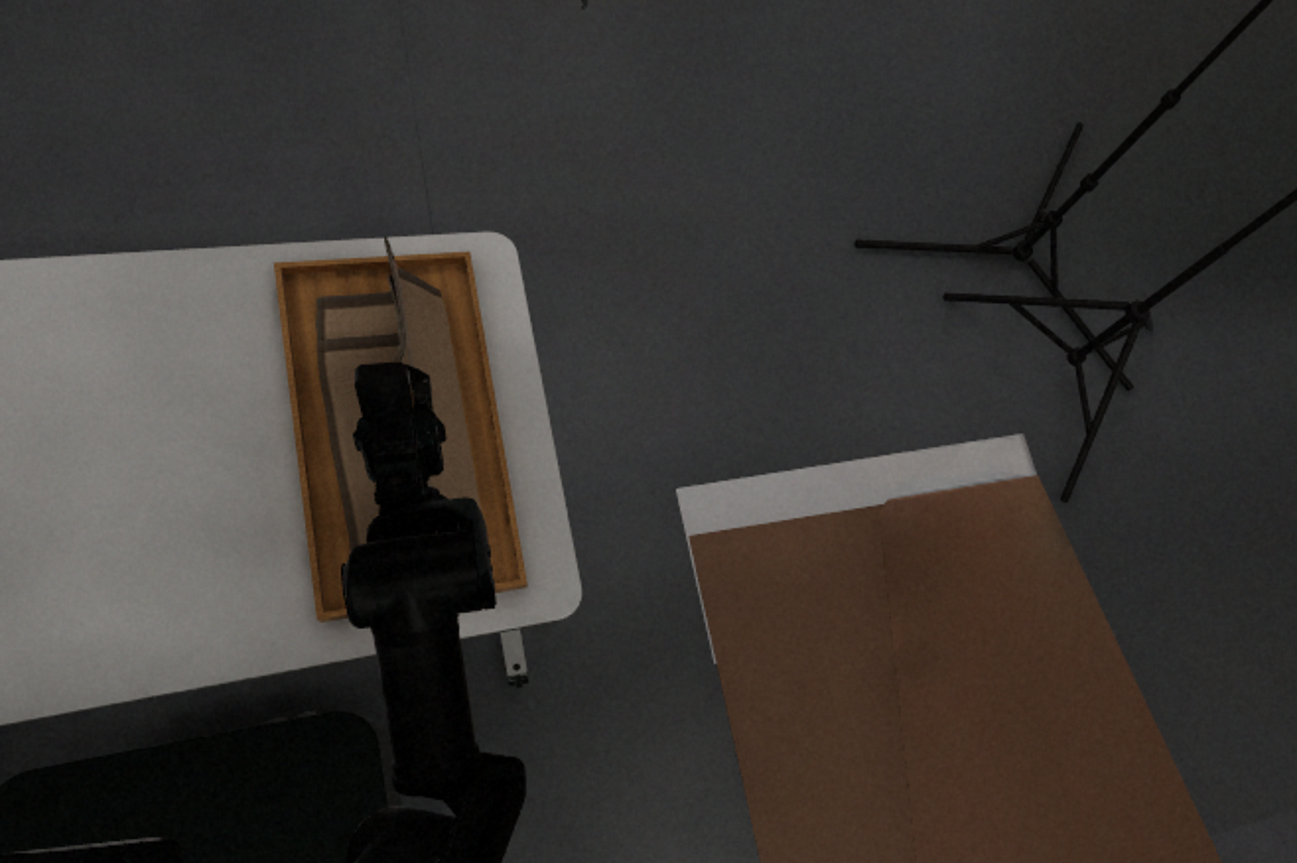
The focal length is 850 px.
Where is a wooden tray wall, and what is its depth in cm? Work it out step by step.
Position in the image: (280, 300)
Edge pixels: (278, 266), (321, 618)
Size in pixels = √((321 - 278)² + (618 - 266)²) = 355 px
Real size ≈ 49.2 cm
Depth = focal length · real size / size in pixels = 850 · 49.2 / 355 = 117.8 cm
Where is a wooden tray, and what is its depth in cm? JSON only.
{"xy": [318, 462], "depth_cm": 113.3}
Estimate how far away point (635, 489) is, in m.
2.064
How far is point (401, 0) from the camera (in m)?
2.265
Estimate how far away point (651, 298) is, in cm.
220.8
